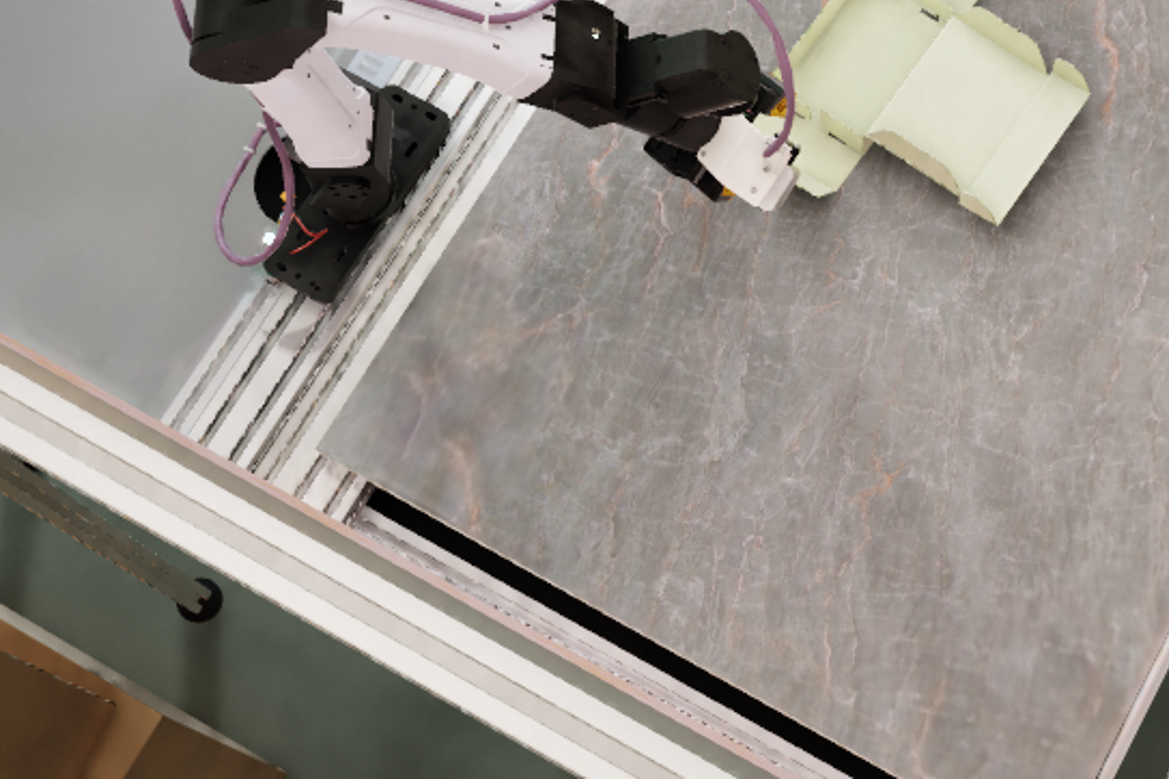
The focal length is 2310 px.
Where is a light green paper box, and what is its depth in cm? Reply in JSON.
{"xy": [984, 125], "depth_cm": 200.2}
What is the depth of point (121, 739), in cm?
218.9
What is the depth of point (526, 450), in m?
1.943
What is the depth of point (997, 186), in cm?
198.2
